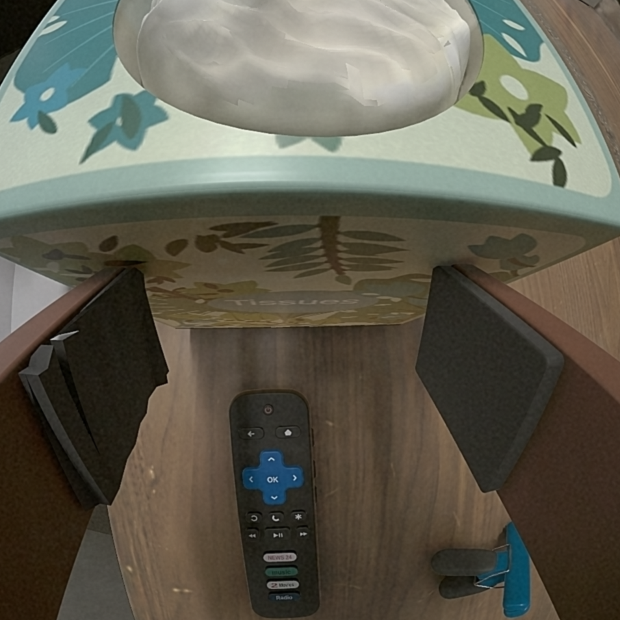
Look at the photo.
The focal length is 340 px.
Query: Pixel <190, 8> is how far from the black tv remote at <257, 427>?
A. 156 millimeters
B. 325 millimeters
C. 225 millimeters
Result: A
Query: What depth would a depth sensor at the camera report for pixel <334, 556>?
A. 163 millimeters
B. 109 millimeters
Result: A
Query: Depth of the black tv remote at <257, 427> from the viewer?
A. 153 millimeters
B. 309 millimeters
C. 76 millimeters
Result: A
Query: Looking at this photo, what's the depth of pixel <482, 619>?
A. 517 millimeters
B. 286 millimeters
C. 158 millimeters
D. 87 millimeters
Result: C
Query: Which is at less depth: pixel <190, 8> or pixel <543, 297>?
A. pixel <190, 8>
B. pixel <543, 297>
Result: A
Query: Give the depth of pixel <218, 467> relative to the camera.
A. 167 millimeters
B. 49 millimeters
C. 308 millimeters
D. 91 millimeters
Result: A
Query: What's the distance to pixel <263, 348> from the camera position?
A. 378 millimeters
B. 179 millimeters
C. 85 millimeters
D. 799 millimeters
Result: B
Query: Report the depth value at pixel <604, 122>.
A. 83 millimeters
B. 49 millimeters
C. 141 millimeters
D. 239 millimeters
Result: D
